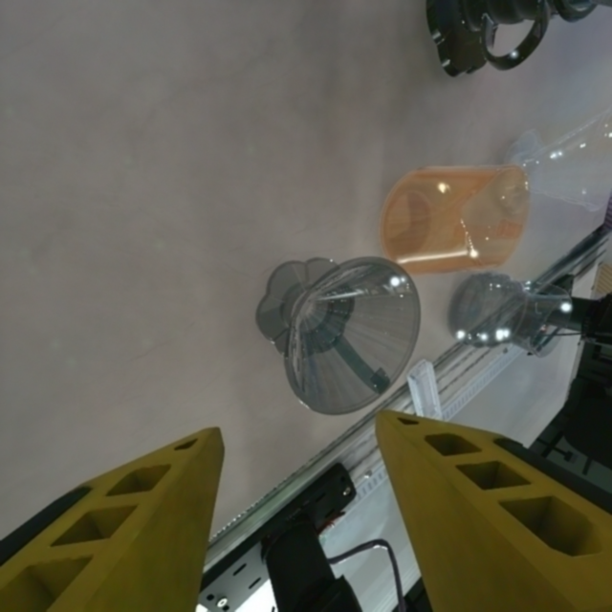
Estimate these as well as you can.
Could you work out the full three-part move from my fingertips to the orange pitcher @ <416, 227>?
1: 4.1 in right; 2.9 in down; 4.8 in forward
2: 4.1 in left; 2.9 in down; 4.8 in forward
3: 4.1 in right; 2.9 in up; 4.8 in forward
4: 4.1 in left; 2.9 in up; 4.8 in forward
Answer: 3
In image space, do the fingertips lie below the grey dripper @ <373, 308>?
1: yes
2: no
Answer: 1
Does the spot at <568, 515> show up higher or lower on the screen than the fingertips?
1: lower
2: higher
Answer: 1
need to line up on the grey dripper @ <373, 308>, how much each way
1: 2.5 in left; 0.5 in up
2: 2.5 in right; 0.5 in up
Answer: 2
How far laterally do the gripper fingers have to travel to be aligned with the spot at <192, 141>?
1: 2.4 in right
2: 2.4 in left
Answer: 2
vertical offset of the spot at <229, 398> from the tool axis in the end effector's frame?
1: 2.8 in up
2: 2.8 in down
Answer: 2
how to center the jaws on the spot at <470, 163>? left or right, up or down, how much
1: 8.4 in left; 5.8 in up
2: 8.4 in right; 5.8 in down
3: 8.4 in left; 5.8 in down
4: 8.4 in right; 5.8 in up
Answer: 4
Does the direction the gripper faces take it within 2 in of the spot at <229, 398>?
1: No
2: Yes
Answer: 1
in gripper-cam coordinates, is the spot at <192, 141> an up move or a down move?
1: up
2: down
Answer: 1
